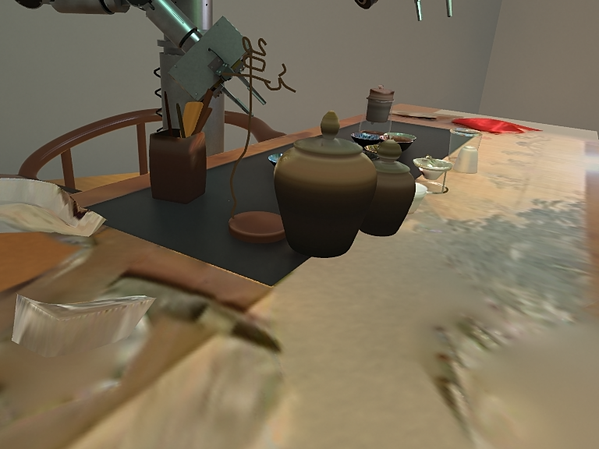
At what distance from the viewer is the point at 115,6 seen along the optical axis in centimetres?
86.5

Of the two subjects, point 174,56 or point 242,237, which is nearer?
point 242,237

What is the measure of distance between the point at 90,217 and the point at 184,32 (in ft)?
1.436

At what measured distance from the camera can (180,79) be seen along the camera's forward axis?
0.843 m

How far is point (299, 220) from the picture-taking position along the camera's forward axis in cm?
55.6

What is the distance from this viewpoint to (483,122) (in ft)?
5.113

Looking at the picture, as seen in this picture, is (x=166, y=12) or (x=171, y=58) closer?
(x=166, y=12)

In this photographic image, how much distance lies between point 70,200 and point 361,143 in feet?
2.630

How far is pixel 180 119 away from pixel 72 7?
0.423 meters

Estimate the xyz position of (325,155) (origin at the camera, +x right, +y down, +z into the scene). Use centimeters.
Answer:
(3.0, -7.9, 52.7)

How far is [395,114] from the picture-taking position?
5.605ft

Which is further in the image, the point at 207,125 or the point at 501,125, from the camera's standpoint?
the point at 501,125

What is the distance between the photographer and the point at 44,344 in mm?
369

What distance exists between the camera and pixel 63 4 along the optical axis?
0.870m

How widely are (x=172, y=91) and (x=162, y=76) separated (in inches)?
1.93

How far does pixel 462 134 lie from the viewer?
1062 mm

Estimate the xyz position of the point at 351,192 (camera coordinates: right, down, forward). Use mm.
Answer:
(60, -36, 528)
